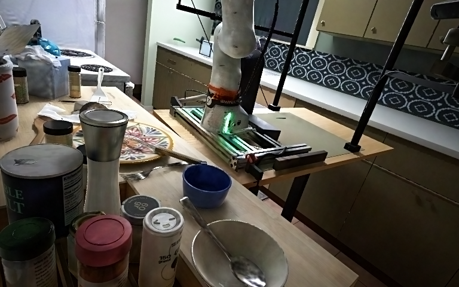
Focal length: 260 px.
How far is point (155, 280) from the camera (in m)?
0.32
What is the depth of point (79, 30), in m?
1.89
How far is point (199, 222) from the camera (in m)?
0.41
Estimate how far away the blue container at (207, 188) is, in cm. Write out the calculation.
Real span ~ 10.2 cm
Edge pixels: (182, 175), (225, 196)
Span in the image = sqrt((225 - 182)**2 + (196 - 175)**2) = 48 px
Depth = focal length * real span / span in the image = 260 * 10.2 / 48 = 55.2 cm
